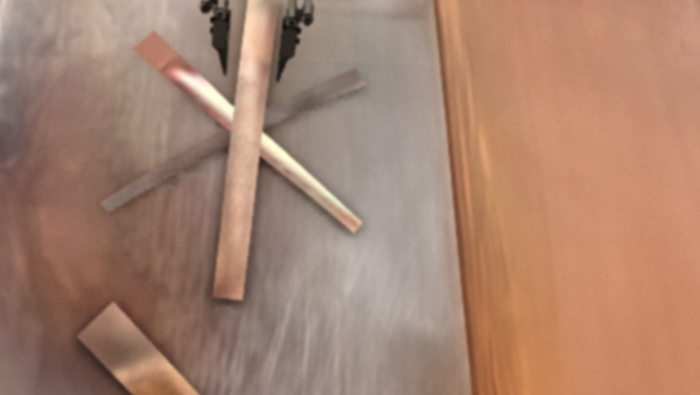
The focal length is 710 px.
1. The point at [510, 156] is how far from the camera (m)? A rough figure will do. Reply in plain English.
In camera coordinates, the point at [510, 156] has a depth of 0.68 m.
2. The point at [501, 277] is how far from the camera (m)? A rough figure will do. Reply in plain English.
In camera coordinates, the point at [501, 277] has a depth of 0.64 m.
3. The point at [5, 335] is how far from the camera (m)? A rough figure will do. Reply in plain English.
In camera coordinates, the point at [5, 335] has a depth of 0.55 m.
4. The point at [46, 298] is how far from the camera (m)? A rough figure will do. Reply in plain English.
In camera coordinates, the point at [46, 298] has a depth of 0.57 m.
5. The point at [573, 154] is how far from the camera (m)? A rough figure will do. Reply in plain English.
In camera coordinates, the point at [573, 154] has a depth of 0.69 m.
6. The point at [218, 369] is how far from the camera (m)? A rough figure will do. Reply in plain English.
In camera coordinates, the point at [218, 369] has a depth of 0.57 m.
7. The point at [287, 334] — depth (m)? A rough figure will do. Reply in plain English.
The range from the camera to the point at [287, 334] is 0.59 m.
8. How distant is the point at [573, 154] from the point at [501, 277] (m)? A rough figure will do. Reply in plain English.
Measured in 3D, the distance from the point at [501, 277] to the point at [573, 154] is 0.14 m.
